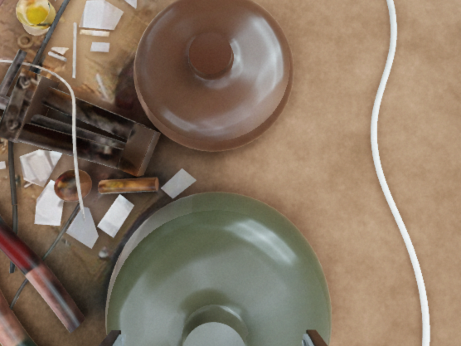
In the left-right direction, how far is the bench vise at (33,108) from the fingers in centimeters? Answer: left 15.6
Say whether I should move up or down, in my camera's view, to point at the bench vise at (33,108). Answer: up
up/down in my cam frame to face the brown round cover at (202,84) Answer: up
